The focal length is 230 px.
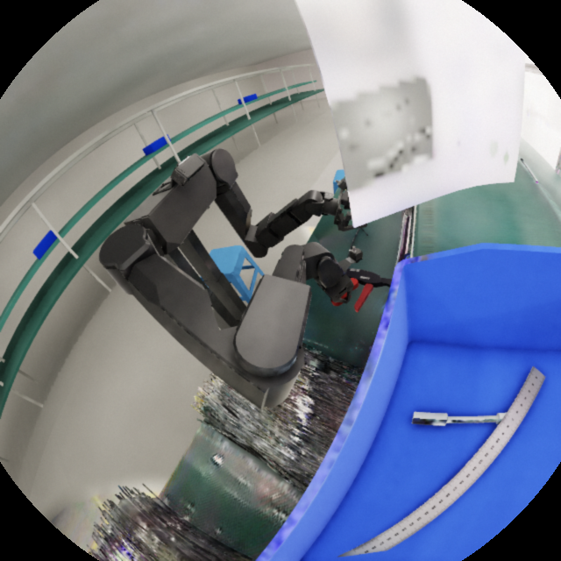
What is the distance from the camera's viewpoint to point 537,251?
10.5cm

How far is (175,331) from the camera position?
1.036 feet

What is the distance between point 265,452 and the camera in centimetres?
50.9

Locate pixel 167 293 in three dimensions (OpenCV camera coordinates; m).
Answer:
(-0.174, 0.020, 0.327)

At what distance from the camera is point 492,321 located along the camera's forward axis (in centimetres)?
18.1

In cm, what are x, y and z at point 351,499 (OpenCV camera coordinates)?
(8.3, 25.3, 17.1)

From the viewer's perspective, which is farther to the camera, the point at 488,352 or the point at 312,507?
the point at 488,352

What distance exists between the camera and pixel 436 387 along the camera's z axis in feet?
0.715

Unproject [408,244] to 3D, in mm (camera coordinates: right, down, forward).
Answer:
(562, -159, 893)

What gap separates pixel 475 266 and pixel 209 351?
0.306 metres

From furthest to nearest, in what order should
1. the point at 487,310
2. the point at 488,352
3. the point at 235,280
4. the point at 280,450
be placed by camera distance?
1. the point at 235,280
2. the point at 280,450
3. the point at 488,352
4. the point at 487,310

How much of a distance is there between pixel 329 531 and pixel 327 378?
46.6 centimetres

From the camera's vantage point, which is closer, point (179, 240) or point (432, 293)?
point (432, 293)

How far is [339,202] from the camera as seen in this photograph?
26.20 inches

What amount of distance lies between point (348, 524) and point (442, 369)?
0.225m

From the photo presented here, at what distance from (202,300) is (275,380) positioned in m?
0.162

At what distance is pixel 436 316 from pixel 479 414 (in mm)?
139

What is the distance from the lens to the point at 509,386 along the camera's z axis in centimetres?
15.8

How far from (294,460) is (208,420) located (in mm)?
313

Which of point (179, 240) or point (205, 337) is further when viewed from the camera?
point (179, 240)

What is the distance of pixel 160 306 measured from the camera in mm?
306

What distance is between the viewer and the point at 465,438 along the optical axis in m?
0.155

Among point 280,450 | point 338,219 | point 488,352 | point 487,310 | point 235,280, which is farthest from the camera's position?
point 235,280
